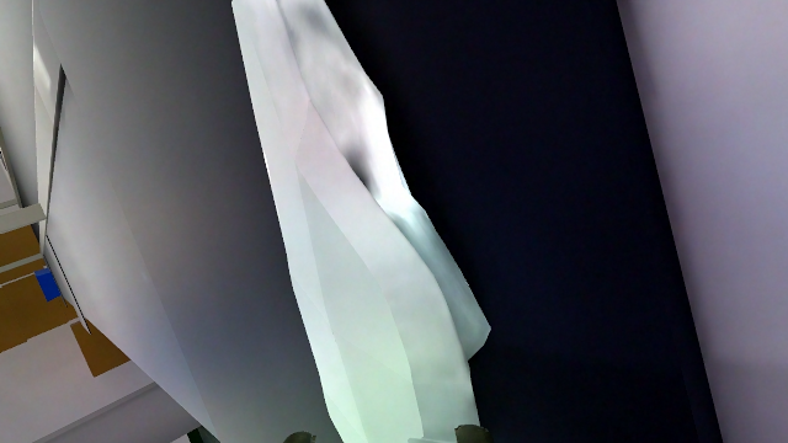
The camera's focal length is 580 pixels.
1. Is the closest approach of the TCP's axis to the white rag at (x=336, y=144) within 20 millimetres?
no
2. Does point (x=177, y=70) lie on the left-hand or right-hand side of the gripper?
left
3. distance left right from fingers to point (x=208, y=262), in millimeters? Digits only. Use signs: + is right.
-73
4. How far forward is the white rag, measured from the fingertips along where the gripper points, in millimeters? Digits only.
32
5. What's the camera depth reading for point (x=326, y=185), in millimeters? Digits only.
102
